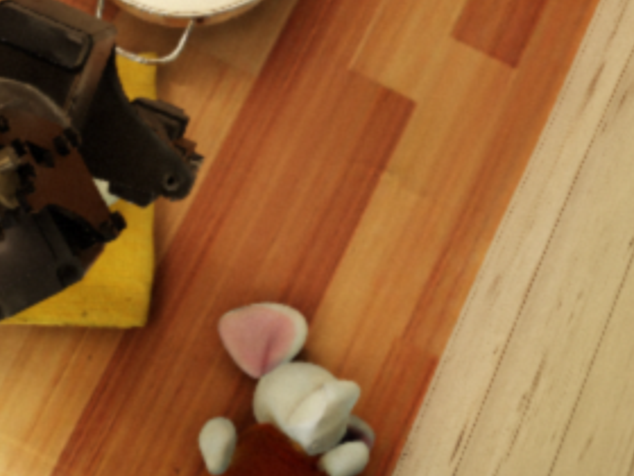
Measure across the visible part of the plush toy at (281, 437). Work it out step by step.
Real size ≈ 5.6 cm
Endpoints: (206, 424), (368, 453)
Size in the image = √((368 - 206)² + (453 - 424)²) = 165 px
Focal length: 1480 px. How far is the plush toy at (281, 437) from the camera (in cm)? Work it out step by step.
Depth = focal length × real size / size in the image = 1480 × 5.6 / 165 = 50.2 cm
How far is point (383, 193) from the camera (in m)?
0.55
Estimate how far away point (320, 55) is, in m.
0.57
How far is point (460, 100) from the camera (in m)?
0.57
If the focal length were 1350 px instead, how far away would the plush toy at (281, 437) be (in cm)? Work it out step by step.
Depth = focal length × real size / size in the image = 1350 × 5.6 / 165 = 45.8 cm
